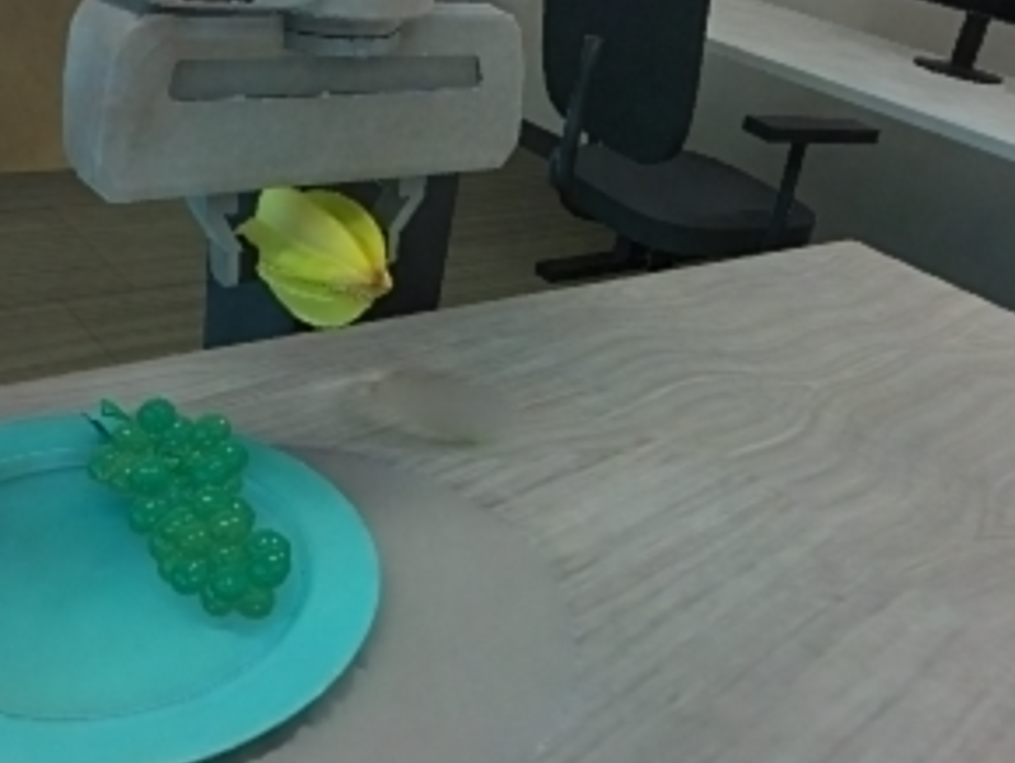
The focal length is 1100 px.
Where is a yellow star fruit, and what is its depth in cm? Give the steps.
Pixel: (337, 243)
Opposite edges: (273, 286), (362, 206)
Size in the image = √((362 - 273)² + (286 - 206)²) = 120 px
Physical size ≈ 5.4 cm
Depth = focal length × physical size / size in the image = 1100 × 5.4 / 120 = 49.5 cm
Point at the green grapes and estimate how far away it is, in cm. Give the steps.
Pixel: (197, 554)
Opposite edges: (147, 540), (244, 452)
Size in the image = √((244 - 147)² + (540 - 452)²) = 131 px
Physical size ≈ 5.6 cm
Depth = focal length × physical size / size in the image = 1100 × 5.6 / 131 = 47.0 cm
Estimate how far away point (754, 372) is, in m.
0.809
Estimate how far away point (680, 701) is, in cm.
48.6
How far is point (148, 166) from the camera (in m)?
0.414
